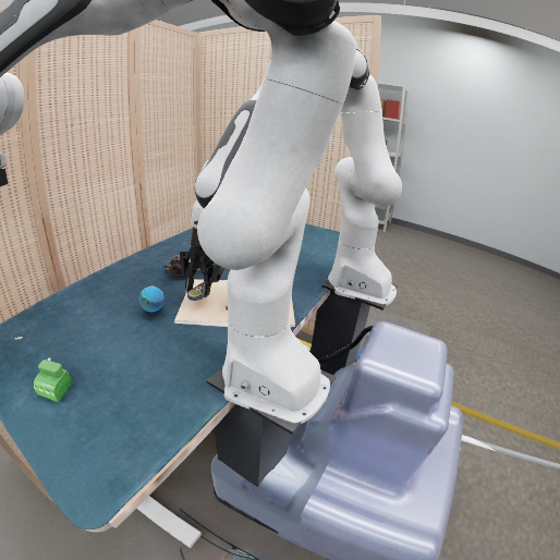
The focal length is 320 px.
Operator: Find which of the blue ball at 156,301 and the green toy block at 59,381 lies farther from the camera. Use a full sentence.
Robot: Comparing the blue ball at 156,301 with the green toy block at 59,381, the object at greater depth is the blue ball.
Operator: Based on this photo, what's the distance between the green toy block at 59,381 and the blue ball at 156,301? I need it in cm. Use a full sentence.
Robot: As the crow flies, the green toy block at 59,381 to the blue ball at 156,301 is 32.5 cm.
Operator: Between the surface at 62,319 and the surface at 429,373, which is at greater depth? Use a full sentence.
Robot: Of the surface at 62,319 and the surface at 429,373, the more distant from the viewpoint is the surface at 62,319.
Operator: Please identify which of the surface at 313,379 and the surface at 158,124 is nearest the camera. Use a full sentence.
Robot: Of the two, the surface at 313,379 and the surface at 158,124, the one nearest the camera is the surface at 313,379.
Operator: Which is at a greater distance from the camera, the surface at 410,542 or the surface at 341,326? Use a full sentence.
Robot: Between the surface at 410,542 and the surface at 341,326, the object deeper in the scene is the surface at 341,326.
